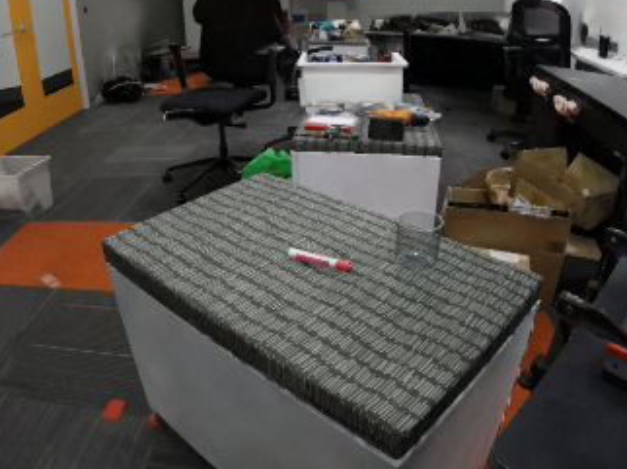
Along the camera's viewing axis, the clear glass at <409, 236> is 0.9 metres out.
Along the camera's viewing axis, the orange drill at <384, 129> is 1.6 metres out.
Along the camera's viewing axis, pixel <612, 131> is 1.5 metres out.
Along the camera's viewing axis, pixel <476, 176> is 2.0 metres out.
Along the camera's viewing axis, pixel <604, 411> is 0.4 metres out.
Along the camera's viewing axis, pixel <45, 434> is 1.2 metres out.
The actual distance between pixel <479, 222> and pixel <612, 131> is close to 0.6 metres.
